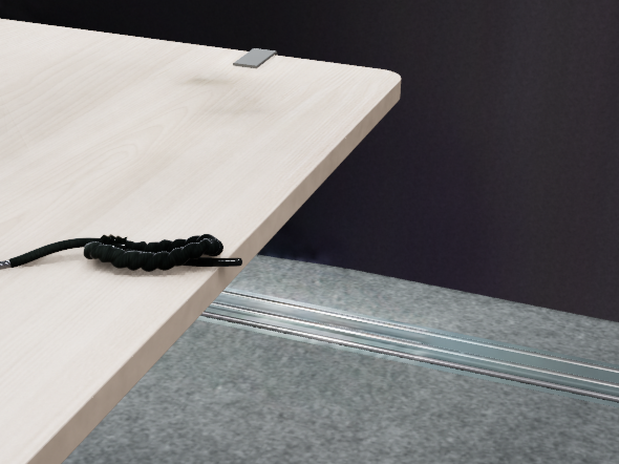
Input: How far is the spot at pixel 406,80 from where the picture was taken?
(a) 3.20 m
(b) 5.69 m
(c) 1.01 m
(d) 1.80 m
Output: d
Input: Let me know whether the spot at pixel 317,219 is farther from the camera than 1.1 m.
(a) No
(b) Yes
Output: b
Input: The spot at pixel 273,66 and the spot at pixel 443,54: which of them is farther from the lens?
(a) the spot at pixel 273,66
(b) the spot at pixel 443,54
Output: b
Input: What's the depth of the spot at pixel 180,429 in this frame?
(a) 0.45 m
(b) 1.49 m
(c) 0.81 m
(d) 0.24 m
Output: b
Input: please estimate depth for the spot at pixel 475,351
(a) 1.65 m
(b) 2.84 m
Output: a
